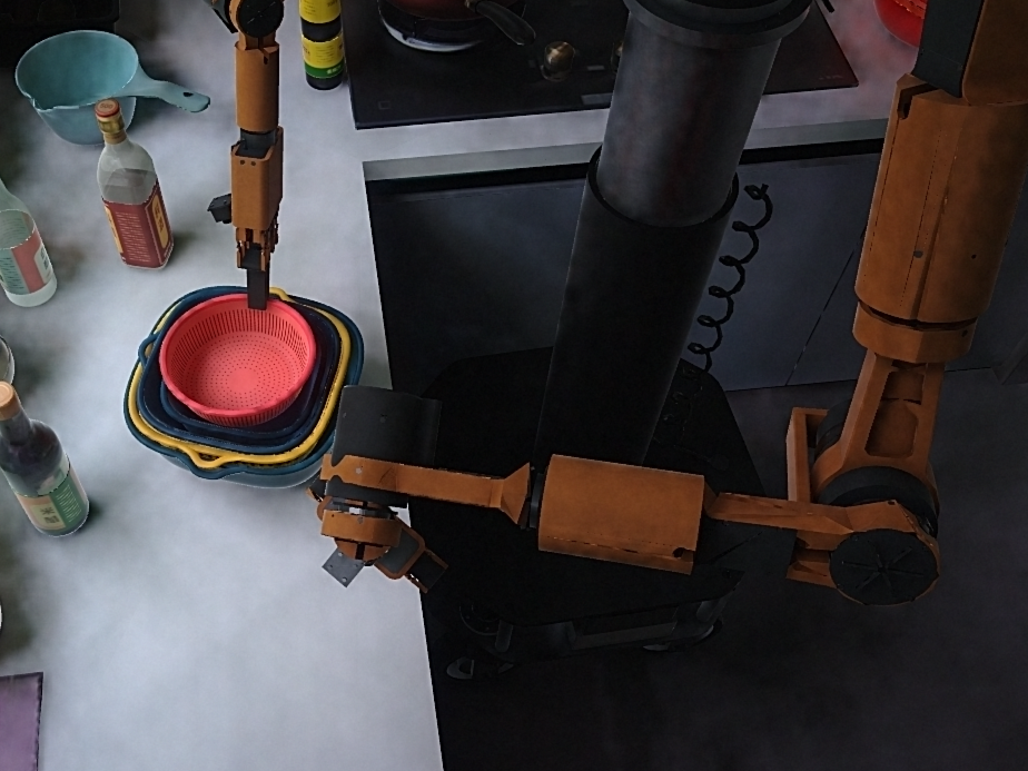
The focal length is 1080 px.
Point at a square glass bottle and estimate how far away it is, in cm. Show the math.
Pixel: (127, 164)
Edge pixels: (105, 209), (161, 193)
Size in pixels = sqrt((161 - 105)^2 + (209 - 193)^2) = 58 px
Physical size ≈ 7.3 cm
Depth = focal length * physical size / size in pixels = 1080 * 7.3 / 58 = 135.9 cm
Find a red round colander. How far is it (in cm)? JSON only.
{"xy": [237, 375], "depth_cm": 125.4}
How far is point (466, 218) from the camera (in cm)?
167.6
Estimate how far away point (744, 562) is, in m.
0.631
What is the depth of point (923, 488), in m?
0.626
